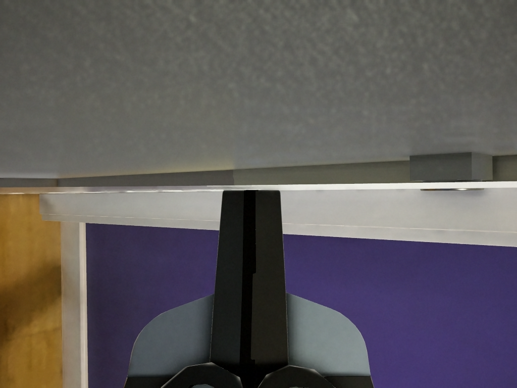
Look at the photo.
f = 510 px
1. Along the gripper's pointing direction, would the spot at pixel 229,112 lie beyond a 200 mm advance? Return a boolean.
False
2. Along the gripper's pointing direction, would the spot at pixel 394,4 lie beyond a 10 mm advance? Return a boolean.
True
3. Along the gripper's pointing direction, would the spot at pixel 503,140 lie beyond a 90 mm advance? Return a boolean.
True
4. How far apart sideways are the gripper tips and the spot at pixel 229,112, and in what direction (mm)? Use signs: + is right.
-12
